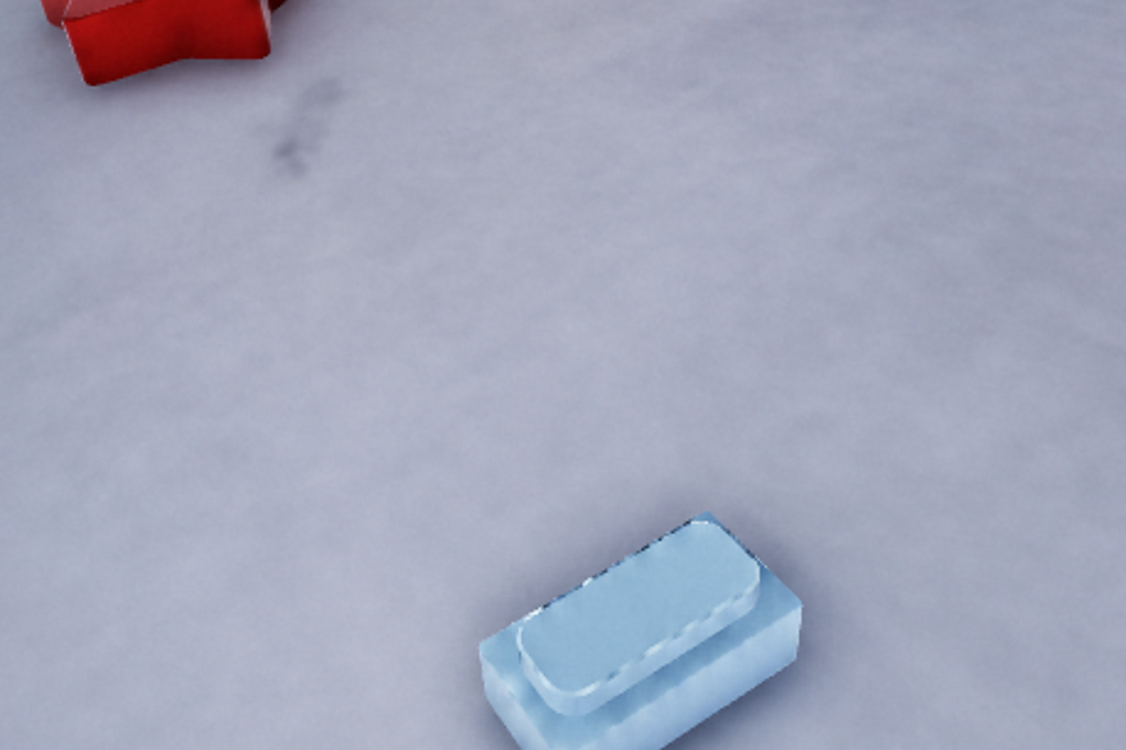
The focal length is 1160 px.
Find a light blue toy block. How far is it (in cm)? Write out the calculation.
Position in the image: (608, 689)
Endpoints: (512, 735), (766, 566)
Size in pixels = sqrt((766 - 512)**2 + (735 - 566)**2) = 305 px
Physical size ~ 3.2 cm
Distance from the camera = focal length * physical size / size in pixels = 1160 * 3.2 / 305 = 12.2 cm
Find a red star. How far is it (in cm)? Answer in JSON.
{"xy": [126, 11], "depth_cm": 24.3}
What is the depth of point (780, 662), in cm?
12.8
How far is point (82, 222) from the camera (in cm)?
21.1
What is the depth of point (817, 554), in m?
0.140
